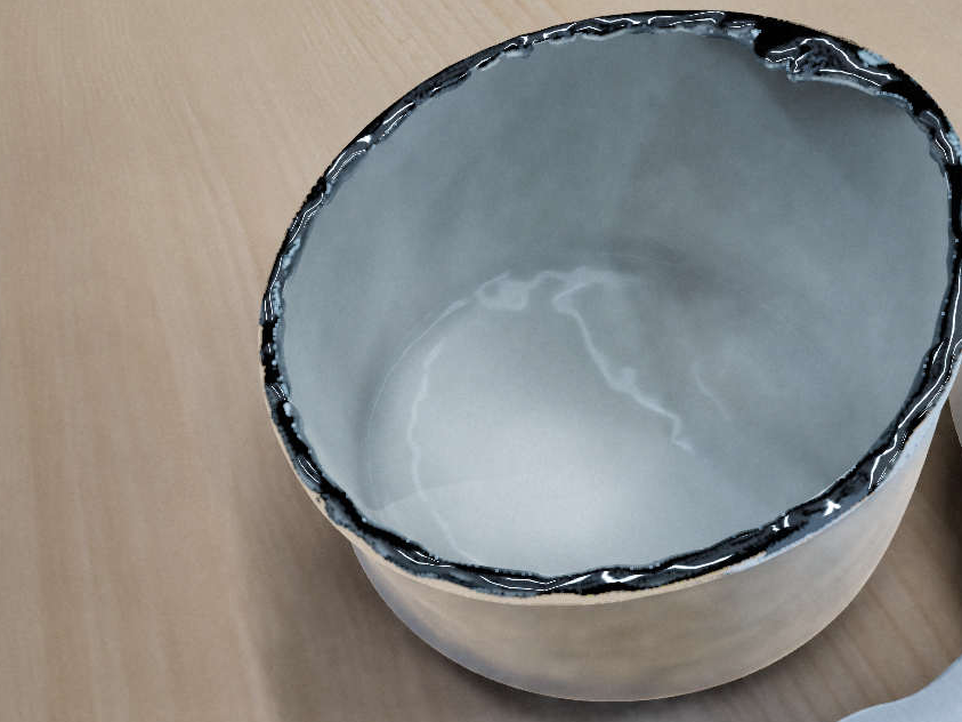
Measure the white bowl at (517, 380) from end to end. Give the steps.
Physical span ≈ 13.8 cm
Edge pixels: (482, 675), (728, 11)
Span in the image = √((728 - 482)² + (675 - 11)²) = 708 px
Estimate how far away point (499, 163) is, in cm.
23.9
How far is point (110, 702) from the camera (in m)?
0.197
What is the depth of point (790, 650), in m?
0.185
